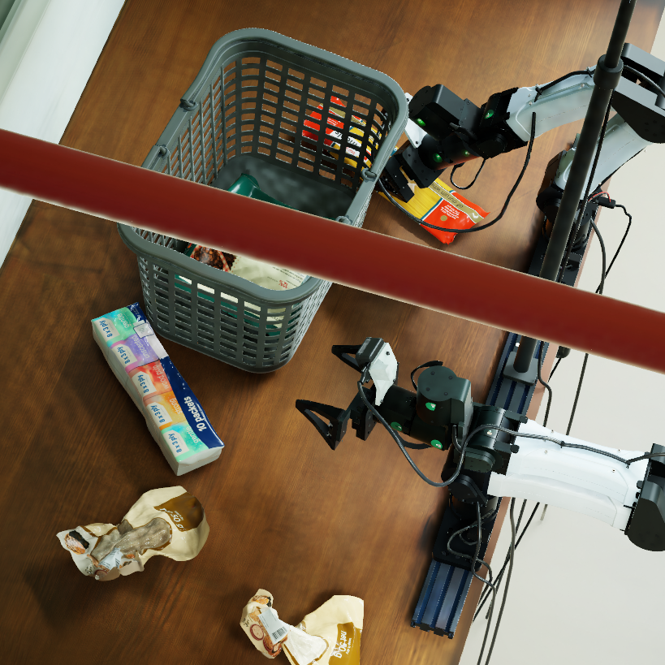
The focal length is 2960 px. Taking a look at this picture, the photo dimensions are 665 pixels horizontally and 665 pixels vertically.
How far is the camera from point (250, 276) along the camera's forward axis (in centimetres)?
424.2

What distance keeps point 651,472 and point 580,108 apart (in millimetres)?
526

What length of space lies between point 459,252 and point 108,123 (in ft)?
1.881

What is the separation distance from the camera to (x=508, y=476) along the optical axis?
400.6 cm

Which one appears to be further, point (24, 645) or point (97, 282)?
point (97, 282)

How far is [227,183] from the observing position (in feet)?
14.502

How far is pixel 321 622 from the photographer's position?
4.013 metres

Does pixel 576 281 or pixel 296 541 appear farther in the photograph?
pixel 576 281

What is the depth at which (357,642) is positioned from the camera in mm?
4013

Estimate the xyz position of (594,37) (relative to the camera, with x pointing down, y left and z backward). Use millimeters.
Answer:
(-466, -414, -4675)

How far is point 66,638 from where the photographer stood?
13.115ft

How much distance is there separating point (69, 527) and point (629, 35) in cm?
126.0

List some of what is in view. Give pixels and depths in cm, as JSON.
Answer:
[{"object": "thin black cable", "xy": [567, 256], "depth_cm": 399.1}, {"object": "grey plastic basket", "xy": [324, 192], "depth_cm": 442.5}, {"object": "tissue pack", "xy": [138, 353], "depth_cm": 419.4}]

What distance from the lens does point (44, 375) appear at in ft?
13.893

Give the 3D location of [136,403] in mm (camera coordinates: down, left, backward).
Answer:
(100, 279, -4201)

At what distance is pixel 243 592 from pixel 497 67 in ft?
3.373

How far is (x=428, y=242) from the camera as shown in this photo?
442.1cm
